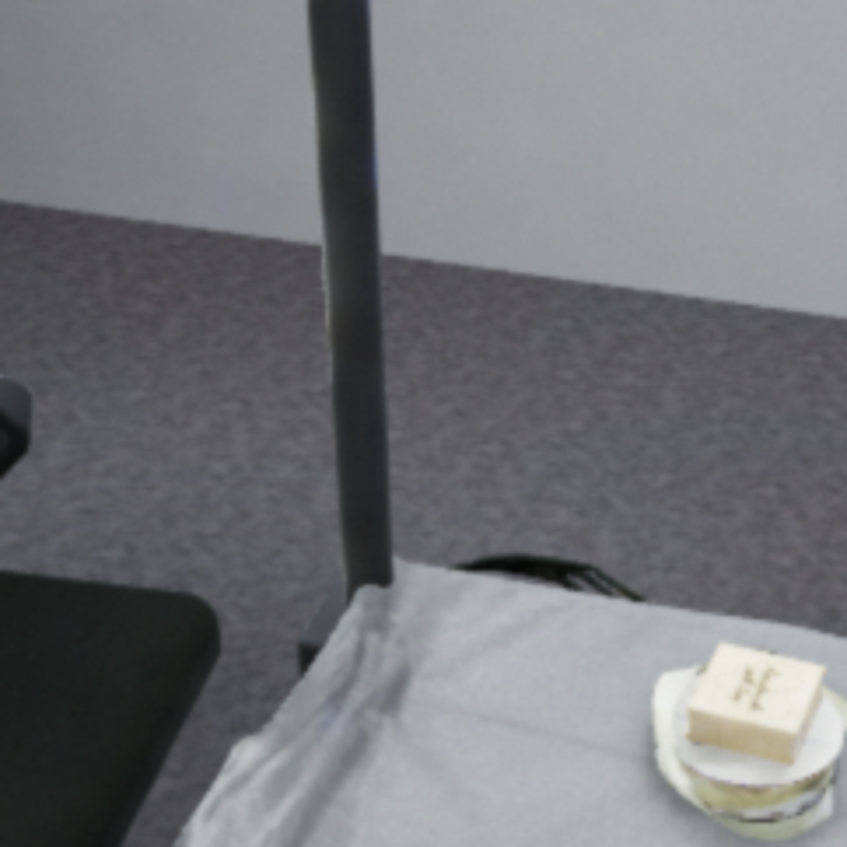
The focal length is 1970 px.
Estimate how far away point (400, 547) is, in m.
2.316
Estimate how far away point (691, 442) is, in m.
2.524
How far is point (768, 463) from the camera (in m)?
2.486
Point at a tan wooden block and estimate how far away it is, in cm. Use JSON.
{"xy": [761, 719], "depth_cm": 85.3}
